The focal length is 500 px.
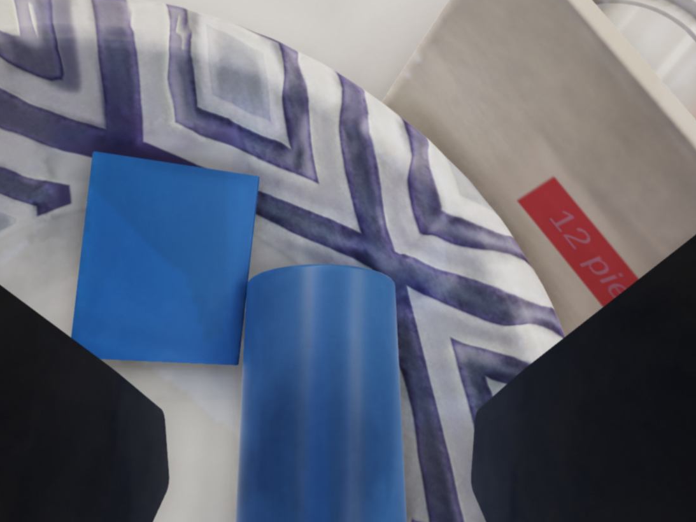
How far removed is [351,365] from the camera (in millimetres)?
83

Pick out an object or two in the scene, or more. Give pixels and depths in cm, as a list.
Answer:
- blue block (155, 226): 9.1 cm
- blue cylinder (335, 471): 7.7 cm

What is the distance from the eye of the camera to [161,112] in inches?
3.70

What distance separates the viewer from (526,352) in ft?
0.301

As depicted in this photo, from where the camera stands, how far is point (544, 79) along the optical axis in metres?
0.094

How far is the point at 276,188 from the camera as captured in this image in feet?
0.348

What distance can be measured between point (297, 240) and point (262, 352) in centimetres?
3.4

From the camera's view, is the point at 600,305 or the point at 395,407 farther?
the point at 600,305

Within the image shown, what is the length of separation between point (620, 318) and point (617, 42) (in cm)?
6.5

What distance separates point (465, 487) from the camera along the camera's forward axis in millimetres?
95

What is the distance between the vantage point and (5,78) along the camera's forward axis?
0.258ft

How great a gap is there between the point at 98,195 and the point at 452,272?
67 millimetres

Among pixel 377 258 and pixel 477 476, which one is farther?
pixel 377 258

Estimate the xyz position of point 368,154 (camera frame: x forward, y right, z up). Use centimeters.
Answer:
(9.7, 0.4, 2.1)

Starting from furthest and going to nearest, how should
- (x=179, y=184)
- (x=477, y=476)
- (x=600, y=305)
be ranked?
(x=600, y=305) → (x=179, y=184) → (x=477, y=476)

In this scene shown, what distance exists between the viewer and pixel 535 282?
96 millimetres

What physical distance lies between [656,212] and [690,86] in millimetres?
41

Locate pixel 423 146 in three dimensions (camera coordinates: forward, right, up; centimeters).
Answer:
(9.8, 1.5, 2.2)
